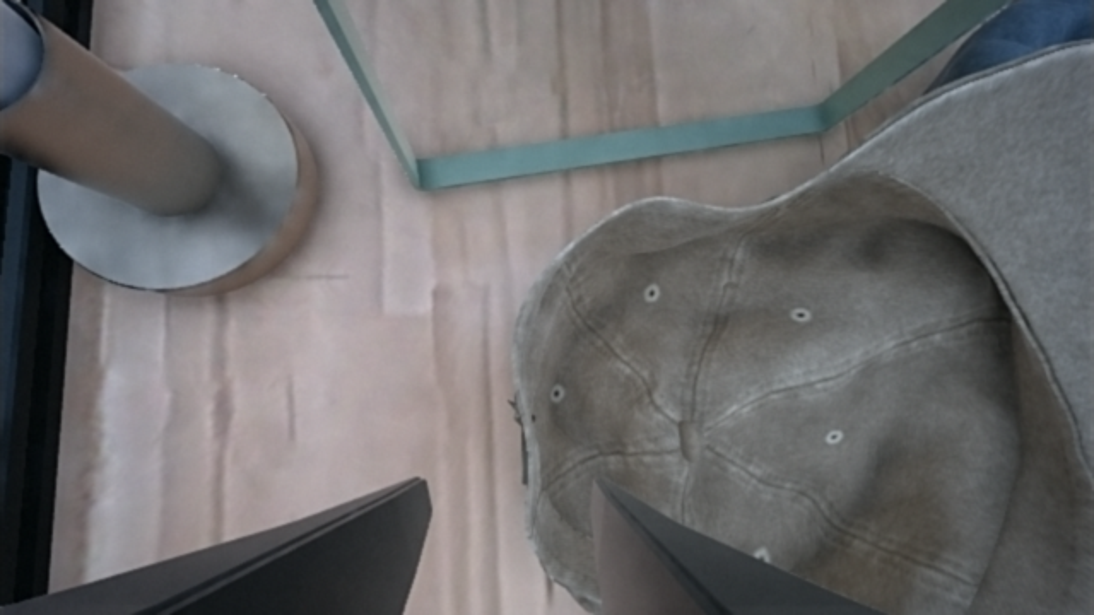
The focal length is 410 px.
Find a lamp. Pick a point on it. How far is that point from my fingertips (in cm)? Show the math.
Where the fingertips would meet: at (510, 493), depth ≈ 9.1 cm
Lamp: at (152, 175), depth ≈ 14.4 cm
Forward = object depth - fingertip depth = 14.4 - 9.1 = 5.3 cm
Right of the fingertips ≈ -13.1 cm
Down from the fingertips ≈ -8.9 cm
Distance = √(forward² + right² + down²) = √(5.3² + (-13.1)² + (-8.9)²) = 16.7 cm
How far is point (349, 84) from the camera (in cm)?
20.2
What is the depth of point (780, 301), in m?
0.177
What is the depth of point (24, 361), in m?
0.158
